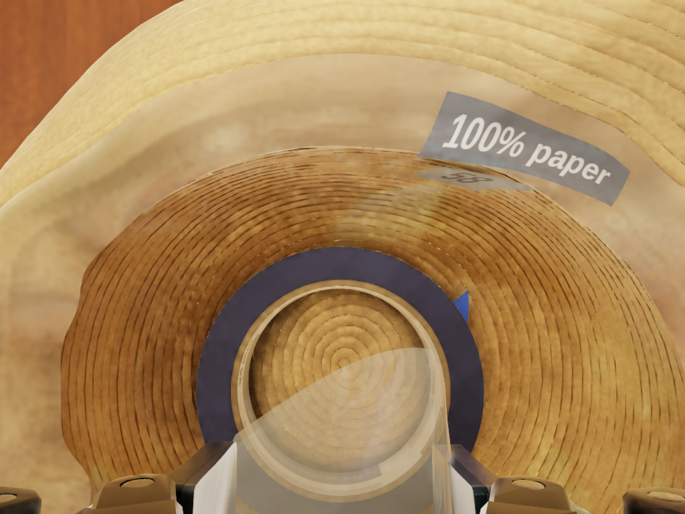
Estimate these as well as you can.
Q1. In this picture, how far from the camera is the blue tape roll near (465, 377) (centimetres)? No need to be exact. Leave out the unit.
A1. 19

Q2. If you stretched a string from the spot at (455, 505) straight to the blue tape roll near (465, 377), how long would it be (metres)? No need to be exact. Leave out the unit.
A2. 0.09

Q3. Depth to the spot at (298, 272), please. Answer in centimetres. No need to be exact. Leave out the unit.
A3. 19

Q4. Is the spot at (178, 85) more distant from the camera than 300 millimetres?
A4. No.

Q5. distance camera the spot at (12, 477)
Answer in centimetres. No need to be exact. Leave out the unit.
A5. 12

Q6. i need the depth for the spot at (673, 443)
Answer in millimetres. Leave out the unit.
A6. 155

